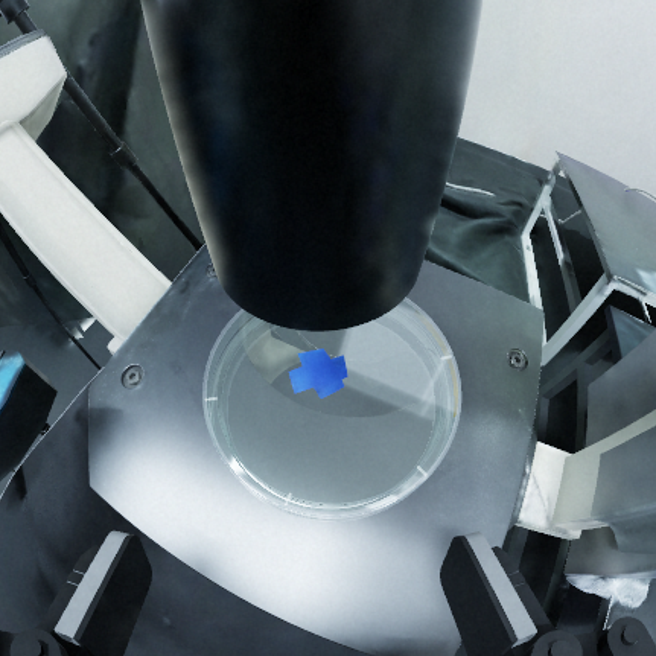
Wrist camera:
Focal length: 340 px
Tell me the distance from the viewpoint to point (524, 369). Measure in millimetres. Number only.
Answer:
148
Point (146, 318): more than 340 millimeters from the lens or not? Return a boolean.
Answer:
false
Looking from the camera, how much further away is point (484, 309) than point (224, 114), in millimetres? Number only.
Answer:
134
Depth to point (609, 490), please. Measure in millimetres. Number only.
Answer:
88
